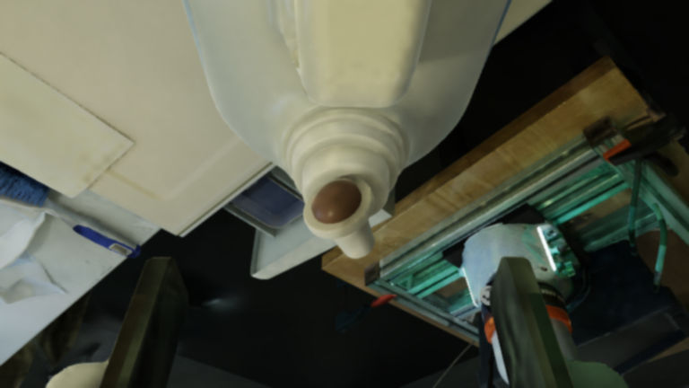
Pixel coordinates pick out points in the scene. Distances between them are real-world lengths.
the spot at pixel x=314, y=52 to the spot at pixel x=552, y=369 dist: 4 inches
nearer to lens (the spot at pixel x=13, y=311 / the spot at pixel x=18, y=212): the spot at pixel x=18, y=212
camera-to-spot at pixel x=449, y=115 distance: 10 inches
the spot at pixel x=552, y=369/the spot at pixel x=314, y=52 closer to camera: the spot at pixel x=552, y=369
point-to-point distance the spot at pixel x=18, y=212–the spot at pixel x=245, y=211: 13 inches
